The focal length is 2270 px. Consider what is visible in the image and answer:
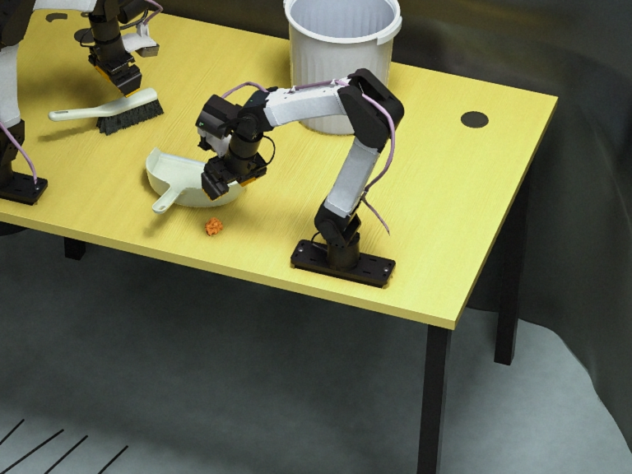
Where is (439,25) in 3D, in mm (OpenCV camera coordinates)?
(268, -461, 4934)

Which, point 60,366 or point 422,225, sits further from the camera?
point 60,366

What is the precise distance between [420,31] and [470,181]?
0.470m

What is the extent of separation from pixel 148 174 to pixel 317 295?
1.500 feet

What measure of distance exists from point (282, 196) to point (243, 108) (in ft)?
1.312

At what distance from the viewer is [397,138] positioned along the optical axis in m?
4.792

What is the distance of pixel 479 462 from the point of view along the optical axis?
509.5 cm

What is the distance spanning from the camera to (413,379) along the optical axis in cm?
530.2

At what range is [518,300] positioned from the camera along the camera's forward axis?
523.5 centimetres

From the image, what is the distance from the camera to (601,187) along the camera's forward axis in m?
4.985

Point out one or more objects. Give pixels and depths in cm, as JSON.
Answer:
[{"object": "small white broom", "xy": [110, 112], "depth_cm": 474.7}]

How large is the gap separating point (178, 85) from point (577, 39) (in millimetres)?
866

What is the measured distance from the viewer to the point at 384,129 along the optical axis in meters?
4.148

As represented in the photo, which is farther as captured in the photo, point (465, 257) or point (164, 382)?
point (164, 382)

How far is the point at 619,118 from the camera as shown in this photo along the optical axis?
482.8 centimetres

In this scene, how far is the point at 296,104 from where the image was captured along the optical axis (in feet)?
13.862

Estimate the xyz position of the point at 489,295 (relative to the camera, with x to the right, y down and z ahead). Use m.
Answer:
(0.417, 0.142, 5.462)

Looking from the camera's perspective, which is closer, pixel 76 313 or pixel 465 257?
pixel 465 257
